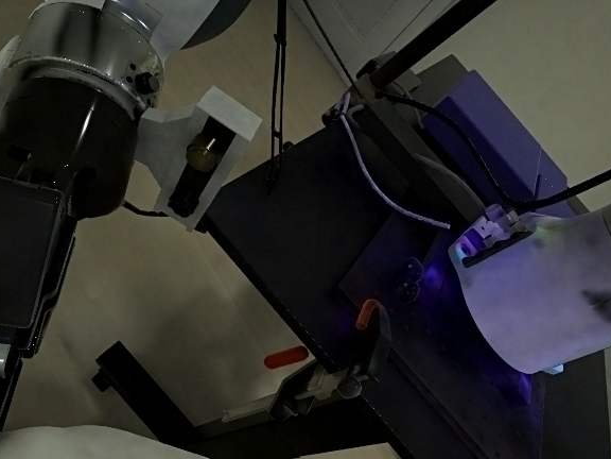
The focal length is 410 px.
### Which is closer: the surface at column 178, row 219, the surface at column 515, row 216?
the surface at column 178, row 219

### Is the surface at column 230, row 162 more in the foreground than the surface at column 520, row 360? (yes/no)
yes

### What's nearer the camera in this picture, the surface at column 271, row 77 or the surface at column 103, row 211?
the surface at column 103, row 211

### Estimate, in the real 3D scene, the distance from the surface at column 515, row 216 to the surface at column 245, row 198. Report lengths in cm.
32 cm

### Distance of the surface at column 245, row 198 from camera < 50 cm? (yes/no)
yes

